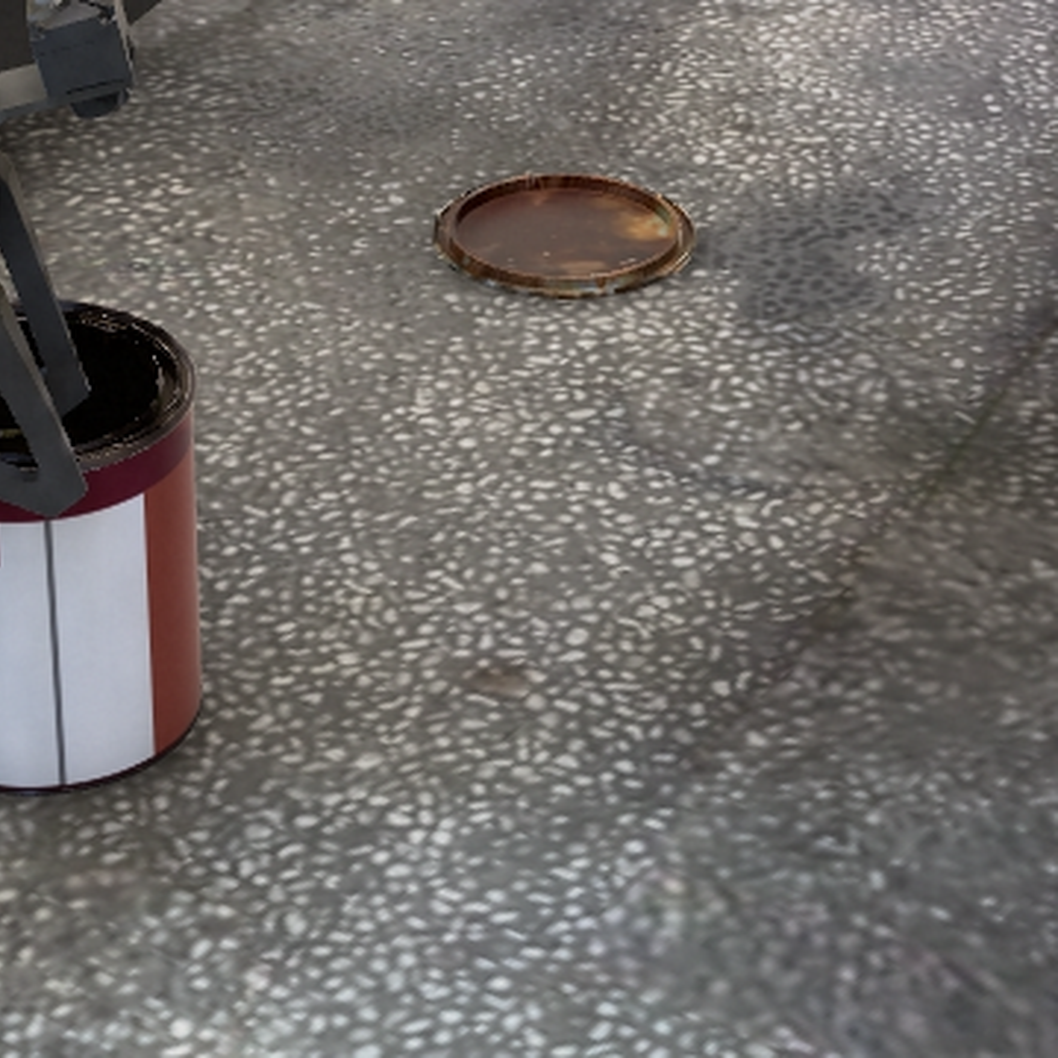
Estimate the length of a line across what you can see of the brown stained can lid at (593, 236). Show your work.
True span: about 10.7 cm
Edges: (432, 236), (696, 236)
Span in the image = 696 - 432 = 264 px
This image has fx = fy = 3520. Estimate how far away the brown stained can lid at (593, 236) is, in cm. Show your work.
Depth = focal length * true span / span in the image = 3520 * 10.7 / 264 = 142.7 cm
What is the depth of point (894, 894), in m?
1.064
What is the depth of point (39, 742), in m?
1.113
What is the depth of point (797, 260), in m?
1.415
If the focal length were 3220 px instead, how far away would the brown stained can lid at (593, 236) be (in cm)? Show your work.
Depth = focal length * true span / span in the image = 3220 * 10.7 / 264 = 130.5 cm
